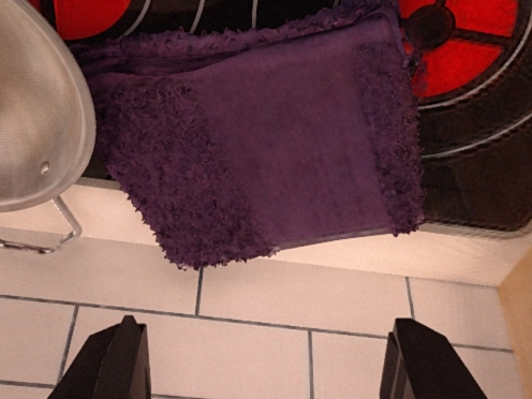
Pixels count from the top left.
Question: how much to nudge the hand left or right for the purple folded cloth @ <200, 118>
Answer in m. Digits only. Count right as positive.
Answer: -0.021

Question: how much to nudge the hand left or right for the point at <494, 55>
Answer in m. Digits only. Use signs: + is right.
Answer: 0.072

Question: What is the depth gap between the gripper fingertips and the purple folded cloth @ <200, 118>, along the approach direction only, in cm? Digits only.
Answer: 8.2

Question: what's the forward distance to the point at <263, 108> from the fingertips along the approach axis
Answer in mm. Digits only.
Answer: 81

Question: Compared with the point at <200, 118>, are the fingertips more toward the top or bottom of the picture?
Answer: Bottom.

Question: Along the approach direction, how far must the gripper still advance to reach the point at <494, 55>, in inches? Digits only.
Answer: 3.8

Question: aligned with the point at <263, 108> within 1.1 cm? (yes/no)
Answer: No.

